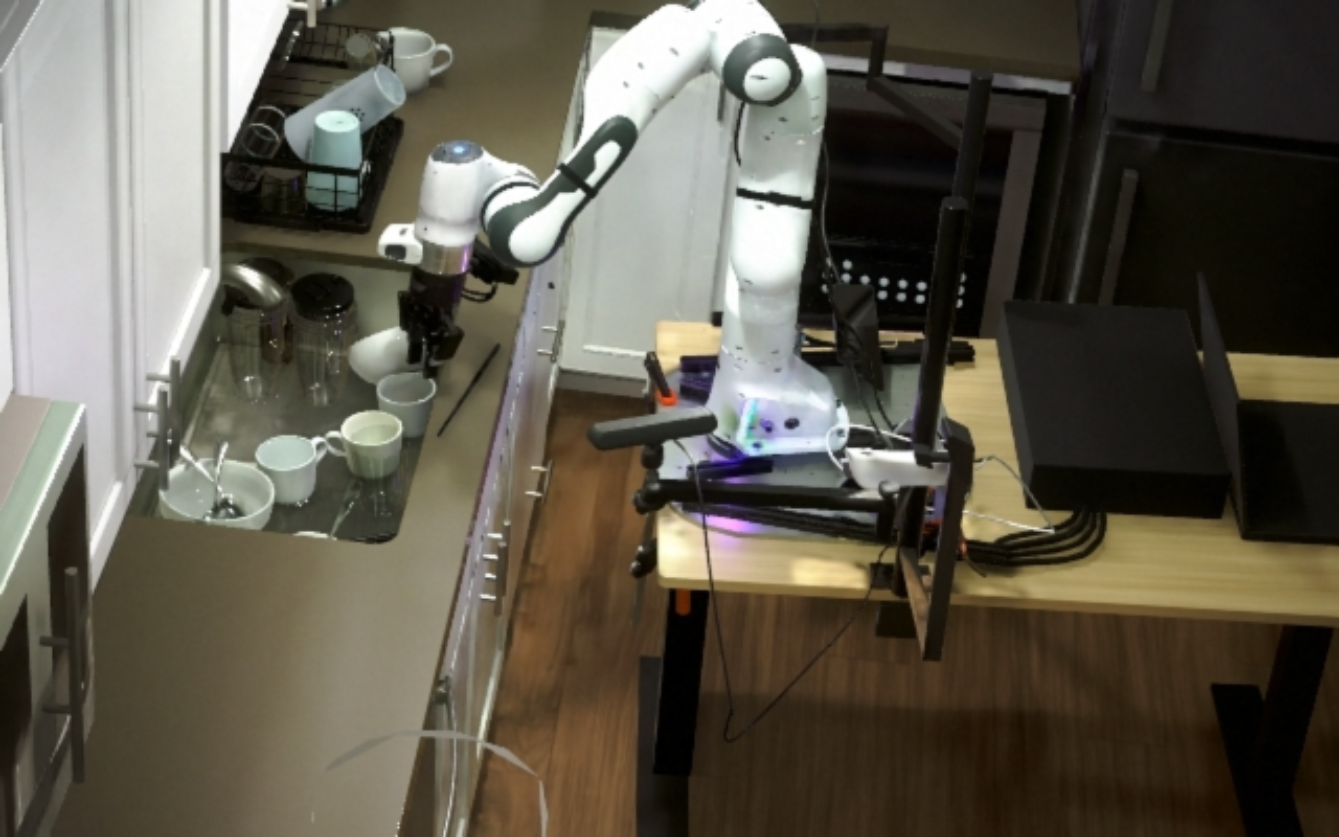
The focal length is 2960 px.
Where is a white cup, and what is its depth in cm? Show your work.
Pixel: (293, 478)
Endpoints: (290, 435), (290, 505)
Span in pixels = 505 - 435 = 70 px
Actual span: about 10.7 cm
Distance = focal length * actual span / span in pixels = 2960 * 10.7 / 70 = 452.5 cm
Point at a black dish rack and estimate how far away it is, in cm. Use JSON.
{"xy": [390, 132], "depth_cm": 486.1}
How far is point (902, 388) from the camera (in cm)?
469.4
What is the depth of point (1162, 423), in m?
4.525
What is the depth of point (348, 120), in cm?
459.8
